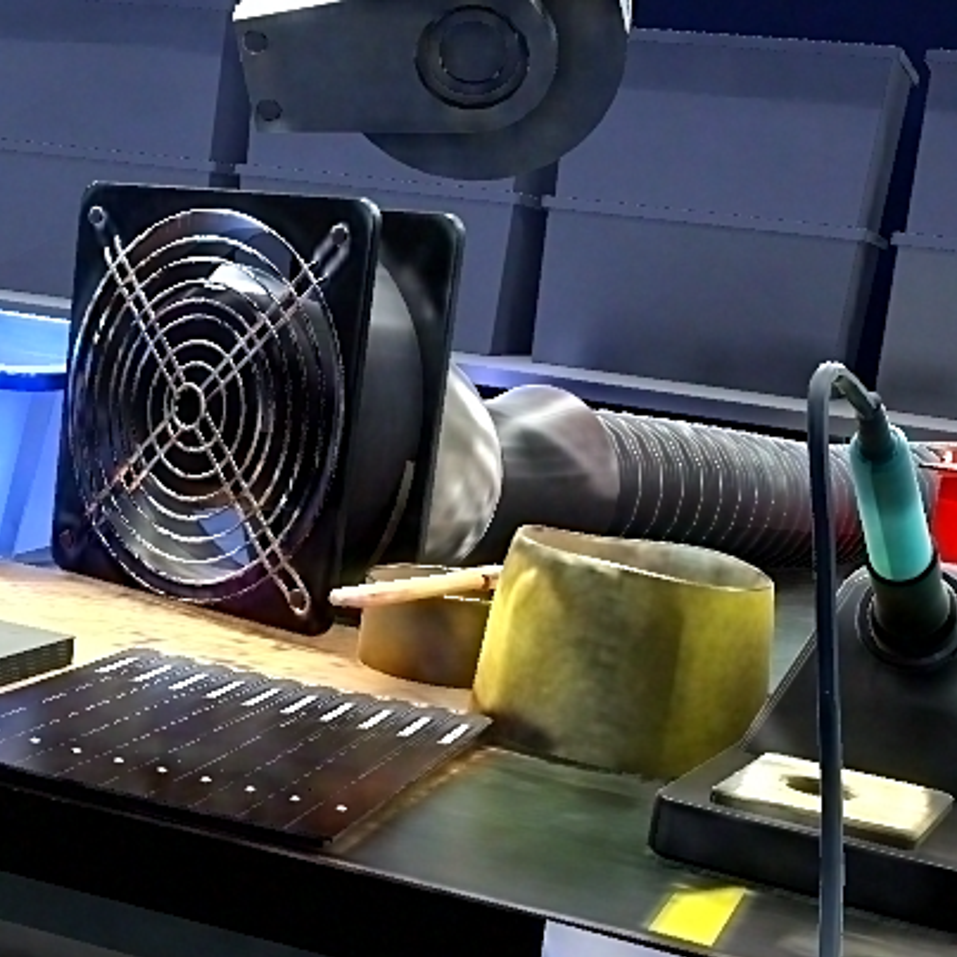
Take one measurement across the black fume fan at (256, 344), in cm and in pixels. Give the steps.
Actual span ≈ 16.3 cm
Opposite edges: (223, 614), (276, 192)
Apparent span = √((276 − 223)² + (614 − 192)²) = 425 px
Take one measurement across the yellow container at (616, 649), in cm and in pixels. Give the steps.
Actual span ≈ 9.3 cm
Opposite edges: (486, 624), (769, 680)
Apparent span = √((769 − 486)² + (680 − 624)²) = 288 px
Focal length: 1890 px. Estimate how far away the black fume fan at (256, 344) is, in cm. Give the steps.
Distance from the camera = focal length × actual span / apparent span = 1890 × 16.3 / 425 = 72.5 cm
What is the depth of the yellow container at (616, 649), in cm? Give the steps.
Distance from the camera = focal length × actual span / apparent span = 1890 × 9.3 / 288 = 61.0 cm
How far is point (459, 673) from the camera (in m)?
0.676
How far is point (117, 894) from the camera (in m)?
0.508
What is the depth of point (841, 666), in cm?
56.9
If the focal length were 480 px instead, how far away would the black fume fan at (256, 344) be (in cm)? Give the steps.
Distance from the camera = focal length × actual span / apparent span = 480 × 16.3 / 425 = 18.4 cm
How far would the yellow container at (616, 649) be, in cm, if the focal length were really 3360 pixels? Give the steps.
Distance from the camera = focal length × actual span / apparent span = 3360 × 9.3 / 288 = 108.5 cm
